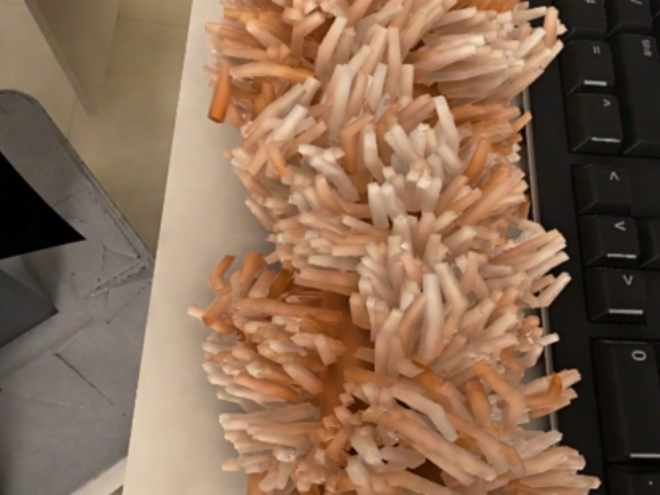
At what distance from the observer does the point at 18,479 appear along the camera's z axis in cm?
58.5

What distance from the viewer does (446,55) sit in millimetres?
141

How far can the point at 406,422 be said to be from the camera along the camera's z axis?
96mm

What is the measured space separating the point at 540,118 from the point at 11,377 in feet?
2.104

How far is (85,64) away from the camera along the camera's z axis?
97.5 cm

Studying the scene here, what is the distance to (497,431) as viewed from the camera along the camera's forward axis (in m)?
0.103

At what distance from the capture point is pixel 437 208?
134 millimetres

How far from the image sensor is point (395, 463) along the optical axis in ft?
0.353

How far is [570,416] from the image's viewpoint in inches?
6.02

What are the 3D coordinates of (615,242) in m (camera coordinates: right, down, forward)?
(0.095, -0.001, 0.169)

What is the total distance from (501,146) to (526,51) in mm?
34

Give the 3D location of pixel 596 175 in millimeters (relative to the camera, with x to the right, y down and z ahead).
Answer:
(93, -24, 178)

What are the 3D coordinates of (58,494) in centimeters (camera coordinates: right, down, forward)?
(-29.0, 27.1, 58.2)

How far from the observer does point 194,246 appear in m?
0.180
